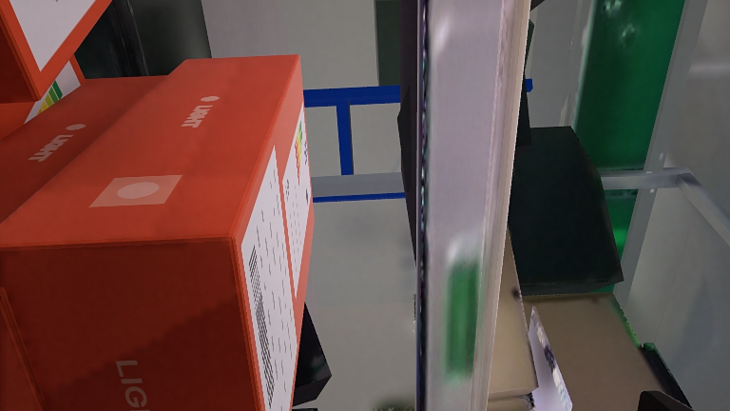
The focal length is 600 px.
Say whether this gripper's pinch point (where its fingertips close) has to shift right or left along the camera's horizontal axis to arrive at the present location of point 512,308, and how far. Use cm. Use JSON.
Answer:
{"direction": "right", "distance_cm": 17.9}

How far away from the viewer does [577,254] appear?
1150 mm

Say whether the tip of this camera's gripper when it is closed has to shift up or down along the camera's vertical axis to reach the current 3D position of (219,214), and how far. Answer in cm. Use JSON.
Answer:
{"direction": "up", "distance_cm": 3.8}

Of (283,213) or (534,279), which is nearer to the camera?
(283,213)

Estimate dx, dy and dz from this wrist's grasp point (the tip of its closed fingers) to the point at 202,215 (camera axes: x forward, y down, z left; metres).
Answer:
(0.031, -0.038, 0.041)

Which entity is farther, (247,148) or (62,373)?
(247,148)

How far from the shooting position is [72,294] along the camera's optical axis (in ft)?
0.443

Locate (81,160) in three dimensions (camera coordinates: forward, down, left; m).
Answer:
(0.175, -0.013, 0.082)

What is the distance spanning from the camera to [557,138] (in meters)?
1.214

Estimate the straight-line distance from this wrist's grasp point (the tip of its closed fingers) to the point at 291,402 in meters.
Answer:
0.107

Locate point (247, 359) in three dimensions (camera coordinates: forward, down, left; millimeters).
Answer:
(144, 37, 28)

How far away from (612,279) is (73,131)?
3.575ft

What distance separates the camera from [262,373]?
0.156 metres

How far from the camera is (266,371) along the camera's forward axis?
16.2 cm

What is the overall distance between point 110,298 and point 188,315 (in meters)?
0.018

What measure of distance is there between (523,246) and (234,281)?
3.528 feet

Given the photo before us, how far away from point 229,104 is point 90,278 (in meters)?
0.103

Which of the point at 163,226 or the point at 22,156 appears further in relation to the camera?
the point at 22,156

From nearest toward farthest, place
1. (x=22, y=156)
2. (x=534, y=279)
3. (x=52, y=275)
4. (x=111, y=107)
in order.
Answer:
(x=52, y=275) < (x=22, y=156) < (x=111, y=107) < (x=534, y=279)

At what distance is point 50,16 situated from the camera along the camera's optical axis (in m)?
0.148

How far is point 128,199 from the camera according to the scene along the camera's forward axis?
0.488 feet

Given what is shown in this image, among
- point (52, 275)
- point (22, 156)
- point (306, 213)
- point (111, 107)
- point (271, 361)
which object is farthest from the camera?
point (306, 213)

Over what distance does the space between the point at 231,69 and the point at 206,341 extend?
0.529 ft

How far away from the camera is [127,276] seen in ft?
0.437

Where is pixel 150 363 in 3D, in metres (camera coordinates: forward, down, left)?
(0.144, 0.038, 0.051)

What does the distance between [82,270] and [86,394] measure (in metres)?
0.036

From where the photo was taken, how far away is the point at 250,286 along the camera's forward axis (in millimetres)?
145
